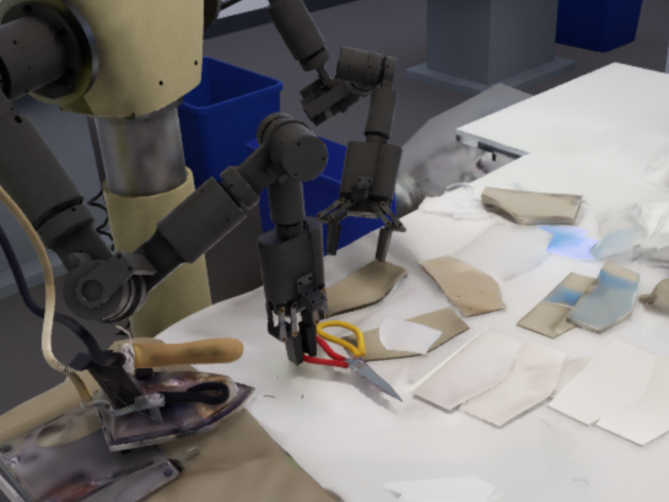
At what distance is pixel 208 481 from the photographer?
1062 millimetres

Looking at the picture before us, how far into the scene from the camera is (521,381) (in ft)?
3.967

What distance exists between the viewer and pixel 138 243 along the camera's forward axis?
1.467 metres

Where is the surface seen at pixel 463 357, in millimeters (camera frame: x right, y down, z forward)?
(194, 161, 1265)

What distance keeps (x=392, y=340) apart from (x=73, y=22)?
25.74 inches

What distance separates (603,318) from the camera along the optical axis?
132.0 centimetres

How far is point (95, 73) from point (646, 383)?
89.6 cm

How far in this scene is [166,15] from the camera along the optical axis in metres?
1.300

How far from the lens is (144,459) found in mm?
1113

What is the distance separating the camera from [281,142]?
1014mm

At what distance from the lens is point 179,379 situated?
1167 mm

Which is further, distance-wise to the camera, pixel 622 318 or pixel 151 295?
pixel 151 295

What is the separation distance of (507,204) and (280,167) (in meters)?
0.750

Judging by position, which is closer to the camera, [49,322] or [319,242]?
[49,322]

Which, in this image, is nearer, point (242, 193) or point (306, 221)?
point (242, 193)

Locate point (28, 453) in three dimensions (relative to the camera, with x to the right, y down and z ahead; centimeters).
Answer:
(-40.8, 27.0, 113.5)

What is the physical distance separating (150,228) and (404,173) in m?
1.742
